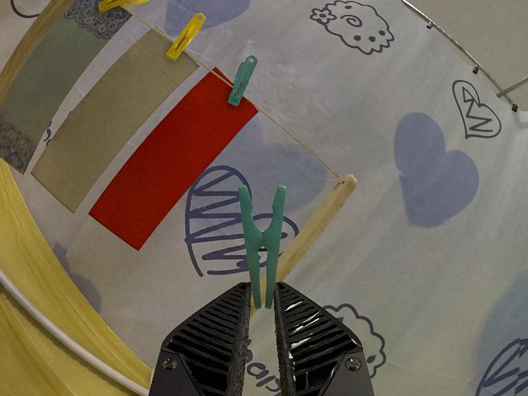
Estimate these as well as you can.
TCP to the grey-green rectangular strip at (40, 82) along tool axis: 4.7 inches
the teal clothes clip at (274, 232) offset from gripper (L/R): 0.2 inches to the right
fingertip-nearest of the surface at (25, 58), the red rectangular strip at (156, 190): The red rectangular strip at (156, 190)
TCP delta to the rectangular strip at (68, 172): 7.9 inches to the left; 1.0 inches up; 4.5 inches forward
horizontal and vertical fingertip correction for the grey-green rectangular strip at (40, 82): 8.9 inches to the left; 4.9 inches up
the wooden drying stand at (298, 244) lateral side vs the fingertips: Right
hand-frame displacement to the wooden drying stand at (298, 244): 1.7 inches to the right; 3.8 inches down; 6.9 inches forward
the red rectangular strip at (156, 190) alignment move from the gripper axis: 4.4 inches to the left; 0.4 inches down
